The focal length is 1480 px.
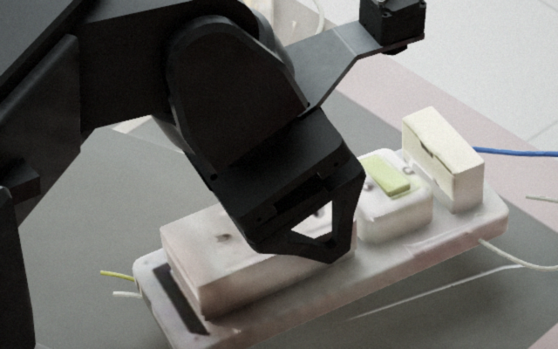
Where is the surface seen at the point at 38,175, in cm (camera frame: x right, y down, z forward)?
(-9.3, 0.1, 57.6)

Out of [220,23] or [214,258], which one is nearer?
[220,23]

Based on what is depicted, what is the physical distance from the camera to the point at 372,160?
817 millimetres

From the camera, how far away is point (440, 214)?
82.2cm

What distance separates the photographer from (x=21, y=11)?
59.8cm

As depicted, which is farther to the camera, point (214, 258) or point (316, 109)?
point (214, 258)

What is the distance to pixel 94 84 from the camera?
2.091 ft

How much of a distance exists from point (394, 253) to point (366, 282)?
23 mm

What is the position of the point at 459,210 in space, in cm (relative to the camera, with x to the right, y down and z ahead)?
(10.0, 2.0, 82.1)

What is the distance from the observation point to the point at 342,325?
849 mm

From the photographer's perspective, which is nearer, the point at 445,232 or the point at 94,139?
the point at 445,232

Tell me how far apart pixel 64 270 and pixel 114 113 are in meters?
0.257

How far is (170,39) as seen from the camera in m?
0.639

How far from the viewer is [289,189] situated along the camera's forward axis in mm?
703

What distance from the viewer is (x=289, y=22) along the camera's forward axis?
1.043 m

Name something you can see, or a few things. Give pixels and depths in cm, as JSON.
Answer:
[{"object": "cream cord", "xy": [520, 261], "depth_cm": 81.1}]

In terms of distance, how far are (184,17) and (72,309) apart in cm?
28.4

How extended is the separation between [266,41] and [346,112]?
29.4 cm
